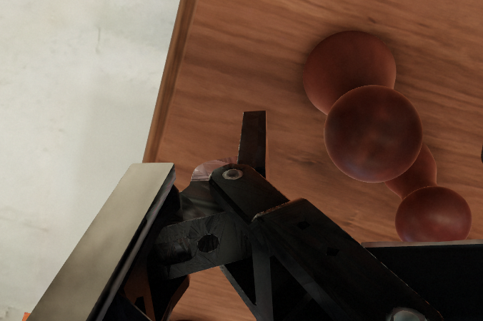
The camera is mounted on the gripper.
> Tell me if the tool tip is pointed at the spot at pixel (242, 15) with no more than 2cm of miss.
No
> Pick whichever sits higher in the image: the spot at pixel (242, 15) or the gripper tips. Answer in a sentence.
In the image, the spot at pixel (242, 15) appears higher than the gripper tips.
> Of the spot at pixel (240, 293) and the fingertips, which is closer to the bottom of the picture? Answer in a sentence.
The spot at pixel (240, 293) is closer to the bottom edge than the fingertips.
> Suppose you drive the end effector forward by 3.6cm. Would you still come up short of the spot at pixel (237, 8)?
Yes
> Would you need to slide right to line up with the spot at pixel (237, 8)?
No
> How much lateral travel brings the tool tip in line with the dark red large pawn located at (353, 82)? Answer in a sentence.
To line the gripper up with the dark red large pawn located at (353, 82), it needs to move 0.4cm to the left.
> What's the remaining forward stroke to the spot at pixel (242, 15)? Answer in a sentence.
The gripper's remaining advance to be level with the spot at pixel (242, 15) is 5.3cm.
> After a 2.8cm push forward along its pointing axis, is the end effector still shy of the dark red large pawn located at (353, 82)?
No
